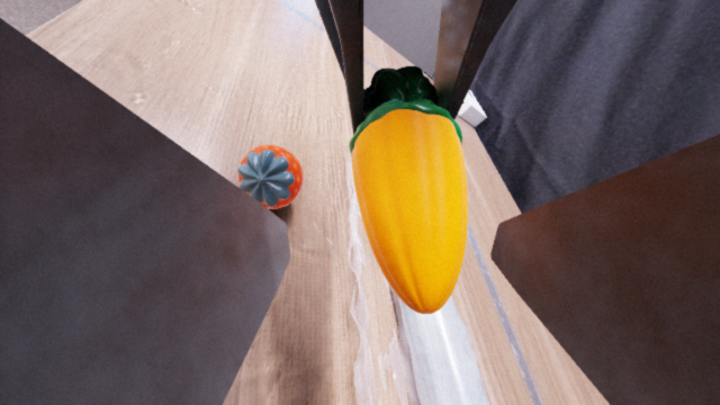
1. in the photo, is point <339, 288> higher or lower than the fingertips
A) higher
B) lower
B) lower
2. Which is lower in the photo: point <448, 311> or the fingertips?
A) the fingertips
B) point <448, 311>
B) point <448, 311>
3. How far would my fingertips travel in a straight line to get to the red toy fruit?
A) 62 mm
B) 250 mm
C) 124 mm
C) 124 mm
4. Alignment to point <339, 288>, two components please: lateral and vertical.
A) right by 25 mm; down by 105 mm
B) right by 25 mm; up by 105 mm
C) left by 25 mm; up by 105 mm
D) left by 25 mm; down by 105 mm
D) left by 25 mm; down by 105 mm
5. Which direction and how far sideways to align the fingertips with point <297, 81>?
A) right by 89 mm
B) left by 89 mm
B) left by 89 mm
